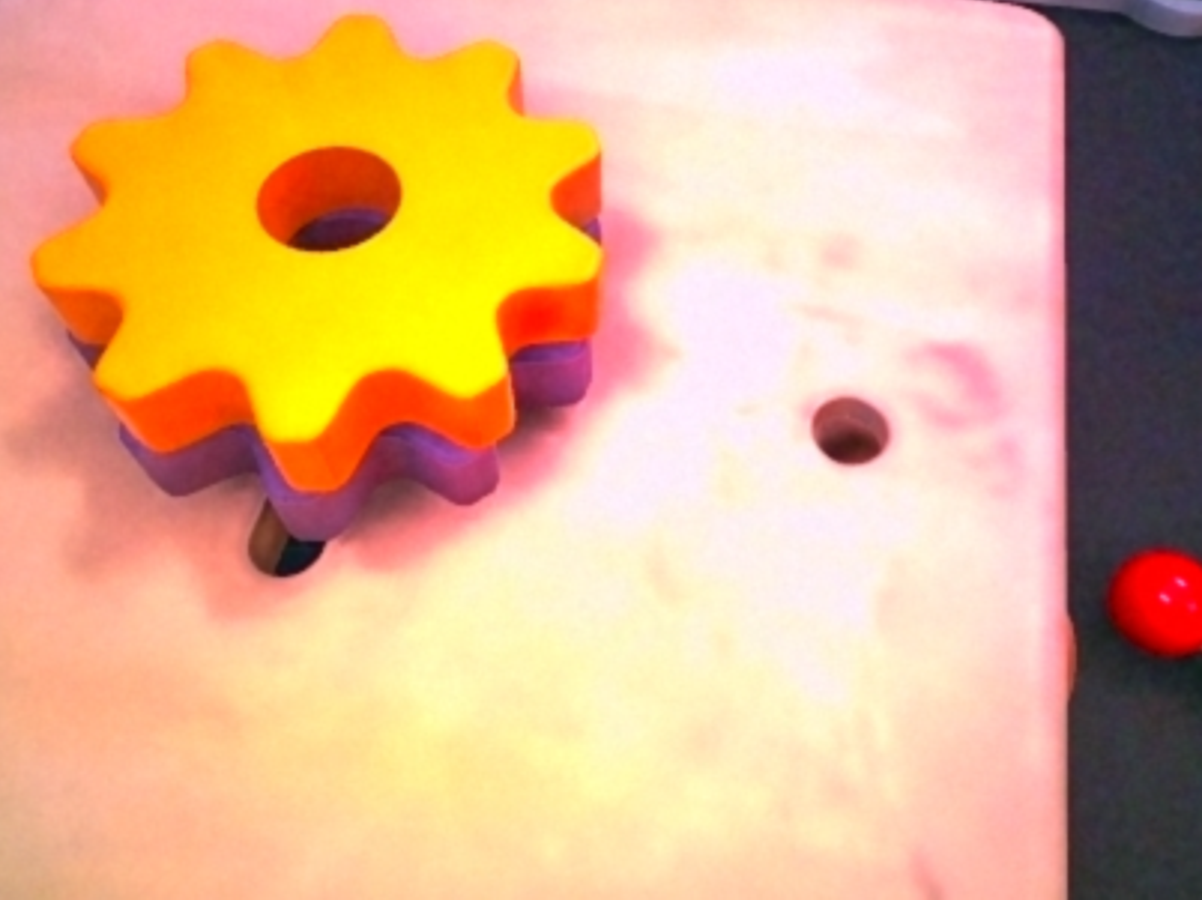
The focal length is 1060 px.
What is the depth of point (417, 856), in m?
0.088
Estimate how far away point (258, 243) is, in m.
0.098
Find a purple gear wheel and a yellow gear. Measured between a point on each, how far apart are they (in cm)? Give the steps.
Purple gear wheel: pixel (207, 461), depth ~ 10.2 cm
Yellow gear: pixel (503, 276), depth ~ 9.7 cm
Offset in the image plane ~ 3.4 cm
Depth offset = 10.2 - 9.7 = 0.5 cm
Straight-line distance = sqrt(offset in the image plane**2 + depth offset**2) = sqrt(3.4**2 + 0.5**2) = 3.4 cm
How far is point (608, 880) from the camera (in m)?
0.088
